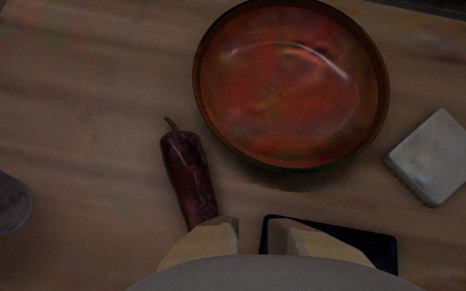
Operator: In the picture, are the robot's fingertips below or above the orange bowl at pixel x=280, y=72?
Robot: Below
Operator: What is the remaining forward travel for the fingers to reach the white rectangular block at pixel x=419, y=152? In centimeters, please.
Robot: 13.2 centimeters
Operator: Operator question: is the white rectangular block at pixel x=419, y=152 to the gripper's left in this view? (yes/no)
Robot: No
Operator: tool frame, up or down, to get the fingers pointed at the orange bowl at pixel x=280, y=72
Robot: Up
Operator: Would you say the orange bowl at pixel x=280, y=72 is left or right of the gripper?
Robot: Right
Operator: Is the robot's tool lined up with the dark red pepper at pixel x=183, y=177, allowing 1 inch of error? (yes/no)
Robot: No
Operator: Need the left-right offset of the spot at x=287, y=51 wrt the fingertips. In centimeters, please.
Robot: 5.7 centimeters right
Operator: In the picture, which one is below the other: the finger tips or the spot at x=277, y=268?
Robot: The spot at x=277, y=268
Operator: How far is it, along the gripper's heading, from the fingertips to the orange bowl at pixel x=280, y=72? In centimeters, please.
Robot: 16.5 centimeters
